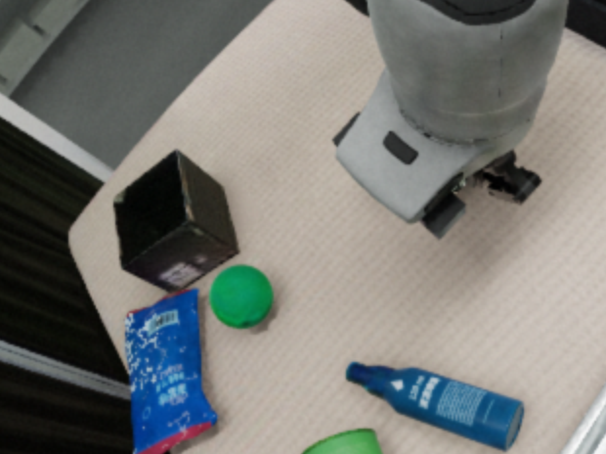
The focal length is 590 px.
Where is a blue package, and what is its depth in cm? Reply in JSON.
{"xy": [157, 404], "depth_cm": 59.0}
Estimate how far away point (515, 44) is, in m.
0.190
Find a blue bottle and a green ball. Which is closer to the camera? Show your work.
Blue bottle: at (505, 413), depth ≈ 41.7 cm
Green ball: at (235, 302), depth ≈ 56.2 cm
Compare the depths: 41.7 < 56.2
Answer: blue bottle
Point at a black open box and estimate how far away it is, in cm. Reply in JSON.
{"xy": [178, 220], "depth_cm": 73.0}
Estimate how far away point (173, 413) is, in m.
0.580
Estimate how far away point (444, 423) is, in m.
0.445
